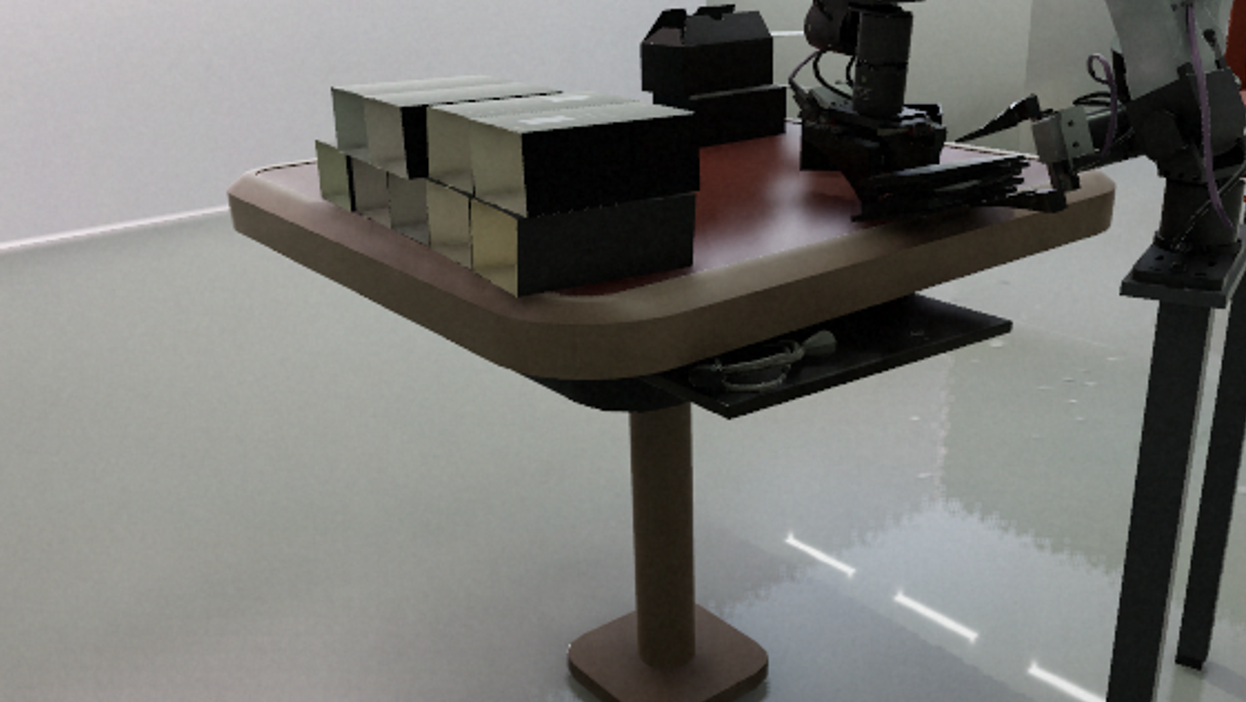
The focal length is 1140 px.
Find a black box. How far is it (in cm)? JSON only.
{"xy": [671, 49], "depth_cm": 164.5}
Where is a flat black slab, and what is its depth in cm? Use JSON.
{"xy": [925, 174], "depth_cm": 114.9}
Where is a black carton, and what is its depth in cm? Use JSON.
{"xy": [551, 161], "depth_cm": 97.4}
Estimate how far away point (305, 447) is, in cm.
260.2
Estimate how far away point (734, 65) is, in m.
1.696
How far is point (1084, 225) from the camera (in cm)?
137.0
